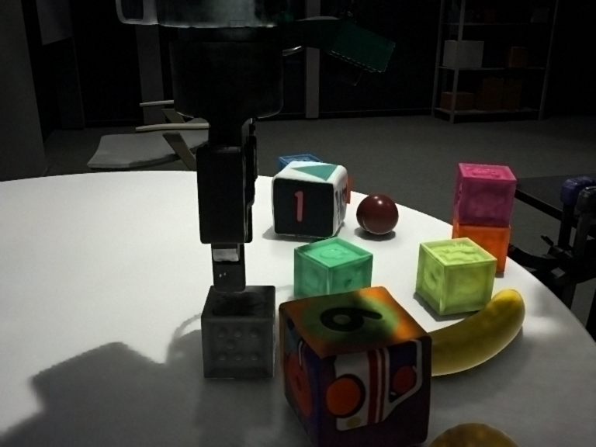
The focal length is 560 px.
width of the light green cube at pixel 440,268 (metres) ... 0.074
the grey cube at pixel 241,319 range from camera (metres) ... 0.419
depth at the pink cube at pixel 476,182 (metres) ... 0.590
